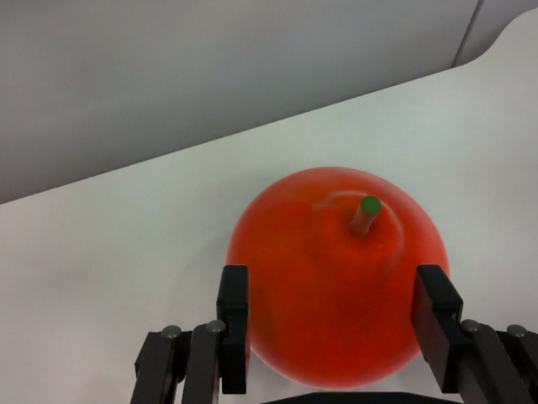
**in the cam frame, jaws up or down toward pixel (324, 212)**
up

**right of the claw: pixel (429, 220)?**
Yes.

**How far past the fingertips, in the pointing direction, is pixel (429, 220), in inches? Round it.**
2

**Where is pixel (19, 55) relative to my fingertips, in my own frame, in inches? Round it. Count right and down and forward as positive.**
-5, -2, +4

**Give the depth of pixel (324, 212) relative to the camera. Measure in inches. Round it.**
6

